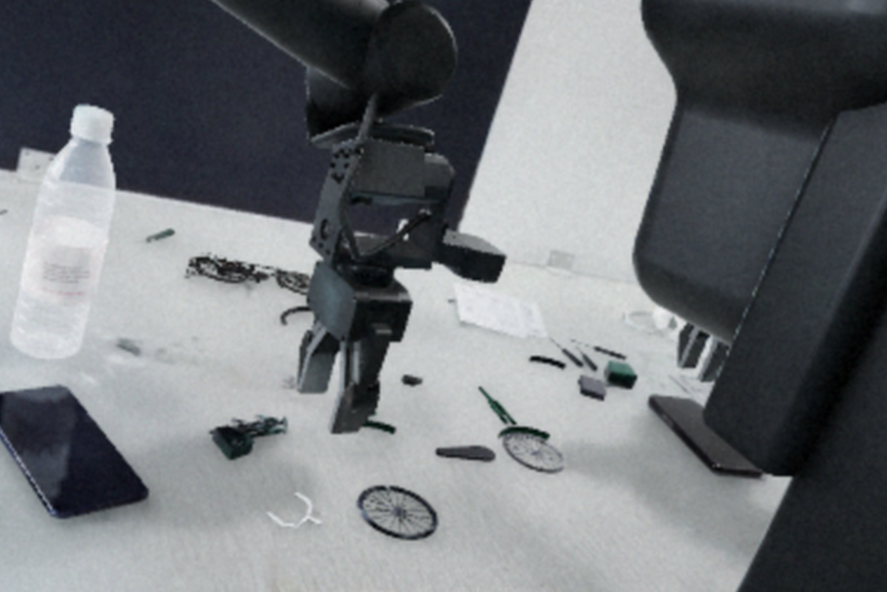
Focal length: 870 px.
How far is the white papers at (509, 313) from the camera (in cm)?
129.0
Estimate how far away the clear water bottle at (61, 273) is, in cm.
80.0
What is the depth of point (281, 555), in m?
0.626
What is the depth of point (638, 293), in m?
1.554
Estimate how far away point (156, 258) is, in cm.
108.5
